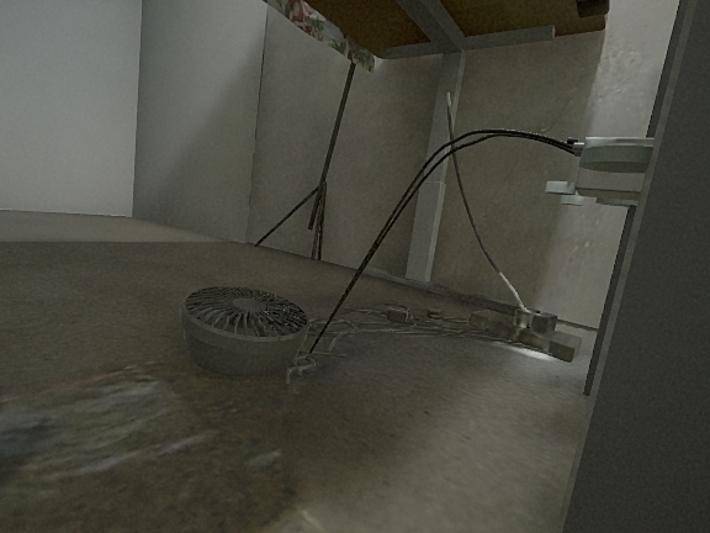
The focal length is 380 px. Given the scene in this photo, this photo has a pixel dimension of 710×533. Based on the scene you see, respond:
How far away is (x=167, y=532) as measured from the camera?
29.2 cm

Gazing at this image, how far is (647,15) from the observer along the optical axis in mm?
1063

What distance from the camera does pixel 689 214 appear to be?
0.690 feet

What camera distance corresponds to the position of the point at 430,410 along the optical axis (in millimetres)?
549

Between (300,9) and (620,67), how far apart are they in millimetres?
929

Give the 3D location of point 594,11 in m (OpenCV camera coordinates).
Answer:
(0.599, -0.640, 0.998)

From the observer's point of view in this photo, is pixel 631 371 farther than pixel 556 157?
No

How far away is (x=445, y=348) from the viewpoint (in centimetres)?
82.2

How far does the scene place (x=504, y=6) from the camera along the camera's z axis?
1053 millimetres

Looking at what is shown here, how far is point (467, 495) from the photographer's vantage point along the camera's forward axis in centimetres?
38.9

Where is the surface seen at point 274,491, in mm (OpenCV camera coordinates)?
(-76, 208, 352)

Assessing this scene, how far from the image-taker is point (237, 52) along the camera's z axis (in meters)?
1.991

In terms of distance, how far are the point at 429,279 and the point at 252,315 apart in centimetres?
93.4

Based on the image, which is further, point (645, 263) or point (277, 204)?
point (277, 204)

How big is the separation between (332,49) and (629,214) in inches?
56.62

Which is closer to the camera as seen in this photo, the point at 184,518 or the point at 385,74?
the point at 184,518

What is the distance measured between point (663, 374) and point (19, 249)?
1543mm

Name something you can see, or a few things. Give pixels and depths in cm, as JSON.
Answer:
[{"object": "fan", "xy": [271, 333], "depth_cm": 60.0}]
